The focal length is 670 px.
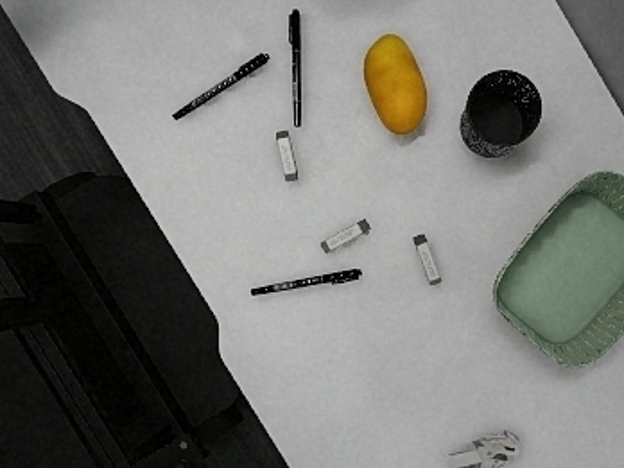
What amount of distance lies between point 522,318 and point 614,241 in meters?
0.150

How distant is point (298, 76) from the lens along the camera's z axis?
0.860 metres

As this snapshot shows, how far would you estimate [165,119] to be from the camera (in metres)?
0.890

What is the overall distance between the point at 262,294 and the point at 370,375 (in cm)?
17.1

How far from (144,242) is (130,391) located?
0.308 meters

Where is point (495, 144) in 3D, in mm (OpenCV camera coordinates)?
(203, -99, 733)

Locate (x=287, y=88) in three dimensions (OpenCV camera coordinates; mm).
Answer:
(-28, -181, 871)

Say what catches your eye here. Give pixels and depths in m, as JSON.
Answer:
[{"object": "black mesh pen holder", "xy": [502, 122], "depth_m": 0.832}, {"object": "yellow mango", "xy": [391, 99], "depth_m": 0.801}, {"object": "crumpled waste paper", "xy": [481, 465], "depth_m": 0.808}, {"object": "green basket", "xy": [546, 287], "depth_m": 0.818}]

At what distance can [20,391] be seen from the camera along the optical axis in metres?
0.912

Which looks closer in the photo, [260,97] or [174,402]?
[260,97]

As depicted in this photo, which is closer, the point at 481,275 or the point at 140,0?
the point at 481,275

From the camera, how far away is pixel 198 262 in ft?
2.884

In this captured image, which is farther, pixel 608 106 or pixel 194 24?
pixel 194 24

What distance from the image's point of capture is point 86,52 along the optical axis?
0.905 metres

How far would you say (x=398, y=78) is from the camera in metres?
0.802

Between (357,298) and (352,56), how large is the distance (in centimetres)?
30.3

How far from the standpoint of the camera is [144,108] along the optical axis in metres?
0.894

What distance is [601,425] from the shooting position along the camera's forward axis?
0.806 m
